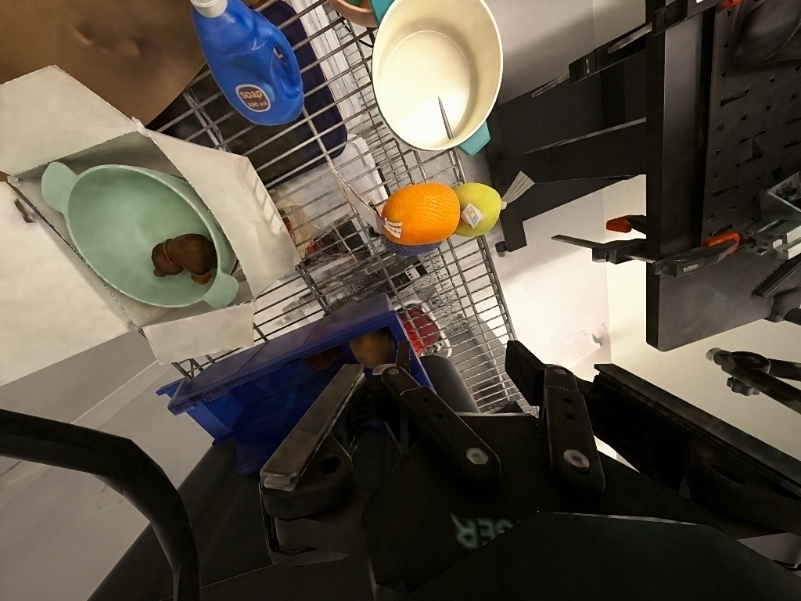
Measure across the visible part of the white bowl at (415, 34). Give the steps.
Actual span ≈ 12.5 cm
Opposite edges: (371, 78), (501, 78)
Span in the image = 501 − 371 = 130 px
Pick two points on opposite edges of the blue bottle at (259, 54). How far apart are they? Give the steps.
Actual span ≈ 7.4 cm
Opposite edges: (212, 75), (288, 42)
Span in the image = √((288 − 212)² + (75 − 42)²) = 83 px
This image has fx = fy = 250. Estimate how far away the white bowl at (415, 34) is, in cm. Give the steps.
Depth = focal length × actual span ÷ span in the image = 250 × 12.5 ÷ 130 = 24.0 cm
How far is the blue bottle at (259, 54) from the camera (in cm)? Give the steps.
Depth = focal length × actual span ÷ span in the image = 250 × 7.4 ÷ 83 = 22.3 cm
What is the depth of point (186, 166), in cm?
20.0
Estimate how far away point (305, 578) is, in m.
0.186
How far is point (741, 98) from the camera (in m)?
0.271
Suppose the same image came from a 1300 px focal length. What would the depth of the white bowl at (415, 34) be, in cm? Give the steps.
Depth = focal length × actual span ÷ span in the image = 1300 × 12.5 ÷ 130 = 125.0 cm
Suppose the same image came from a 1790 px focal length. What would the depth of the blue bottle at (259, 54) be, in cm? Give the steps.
Depth = focal length × actual span ÷ span in the image = 1790 × 7.4 ÷ 83 = 159.6 cm
